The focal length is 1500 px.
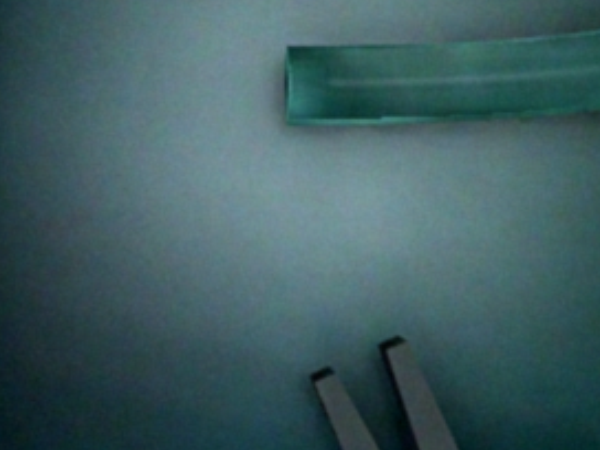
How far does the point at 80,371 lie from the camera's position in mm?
168

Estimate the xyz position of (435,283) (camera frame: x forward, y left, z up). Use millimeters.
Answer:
(171, -15, -7)

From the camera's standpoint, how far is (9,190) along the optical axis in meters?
0.167

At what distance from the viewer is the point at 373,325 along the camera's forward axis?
17.1cm

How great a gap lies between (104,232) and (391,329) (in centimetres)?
3.4

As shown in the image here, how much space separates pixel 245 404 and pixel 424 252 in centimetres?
2.7

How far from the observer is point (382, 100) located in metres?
0.161

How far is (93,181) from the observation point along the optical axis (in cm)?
16.8

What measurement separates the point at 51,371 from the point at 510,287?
0.053 m

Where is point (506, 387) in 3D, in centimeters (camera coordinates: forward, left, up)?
(17.2, -2.4, -1.9)

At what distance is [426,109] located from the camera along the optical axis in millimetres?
162

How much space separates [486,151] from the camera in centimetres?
17.1

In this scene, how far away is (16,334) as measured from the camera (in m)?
0.167

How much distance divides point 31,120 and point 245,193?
2.5 centimetres

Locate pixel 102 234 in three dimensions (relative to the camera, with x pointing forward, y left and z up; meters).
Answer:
(0.168, 0.022, -0.001)

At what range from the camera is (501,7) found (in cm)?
17.1
